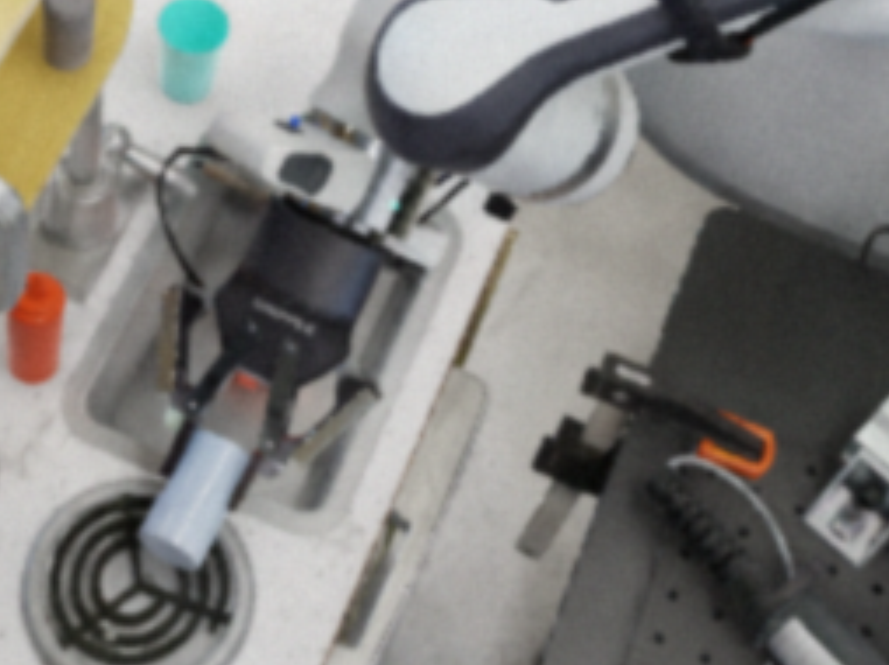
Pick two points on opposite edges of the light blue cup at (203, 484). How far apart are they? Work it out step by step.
Real span ≈ 7.5 cm
Edges: (162, 559), (228, 441)
Span in the image = sqrt((228 - 162)^2 + (559 - 441)^2) = 135 px
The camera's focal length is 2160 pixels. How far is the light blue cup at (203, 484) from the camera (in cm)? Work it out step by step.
Distance = focal length * real span / span in the image = 2160 * 7.5 / 135 = 120.0 cm
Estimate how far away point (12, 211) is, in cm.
96.2
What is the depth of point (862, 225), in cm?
158.7
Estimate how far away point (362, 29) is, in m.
1.193
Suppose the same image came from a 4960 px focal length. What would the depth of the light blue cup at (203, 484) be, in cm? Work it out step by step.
Distance = focal length * real span / span in the image = 4960 * 7.5 / 135 = 275.6 cm
